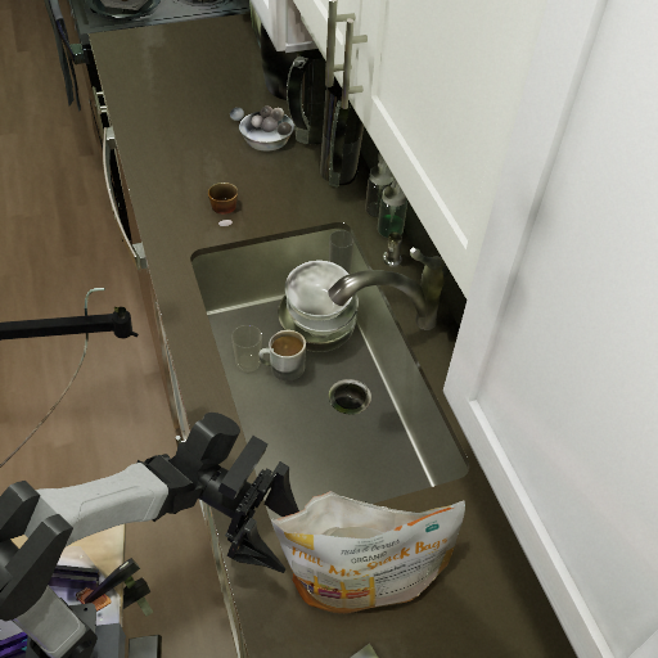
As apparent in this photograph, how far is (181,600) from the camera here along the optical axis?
2194 mm

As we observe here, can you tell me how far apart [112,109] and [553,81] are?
172.0 centimetres

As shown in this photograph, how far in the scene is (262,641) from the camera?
4.069ft

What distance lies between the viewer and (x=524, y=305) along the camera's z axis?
2.569ft

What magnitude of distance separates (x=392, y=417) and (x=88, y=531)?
0.945 m

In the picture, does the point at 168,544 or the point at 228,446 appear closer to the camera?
the point at 228,446

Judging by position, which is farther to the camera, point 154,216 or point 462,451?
point 154,216

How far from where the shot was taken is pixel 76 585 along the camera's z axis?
132.7cm

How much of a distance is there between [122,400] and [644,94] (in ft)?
7.520

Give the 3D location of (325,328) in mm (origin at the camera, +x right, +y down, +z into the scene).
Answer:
(-8, -2, 1875)

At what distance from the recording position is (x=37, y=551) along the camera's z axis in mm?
857

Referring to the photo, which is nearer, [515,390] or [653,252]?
[653,252]

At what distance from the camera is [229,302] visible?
6.464ft

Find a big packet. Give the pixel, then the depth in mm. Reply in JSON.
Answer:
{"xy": [382, 558], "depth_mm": 1130}

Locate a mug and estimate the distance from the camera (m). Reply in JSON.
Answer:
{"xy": [291, 365], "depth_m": 1.789}

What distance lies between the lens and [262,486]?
1.119 meters

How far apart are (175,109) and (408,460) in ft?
3.755

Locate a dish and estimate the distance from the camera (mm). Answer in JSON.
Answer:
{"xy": [261, 136], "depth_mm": 2067}

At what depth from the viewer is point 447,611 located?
128.4 cm

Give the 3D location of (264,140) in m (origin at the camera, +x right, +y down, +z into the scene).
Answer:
(-0.170, -0.494, 2.057)

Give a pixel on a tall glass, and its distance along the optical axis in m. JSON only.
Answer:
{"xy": [338, 251], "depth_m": 1.859}
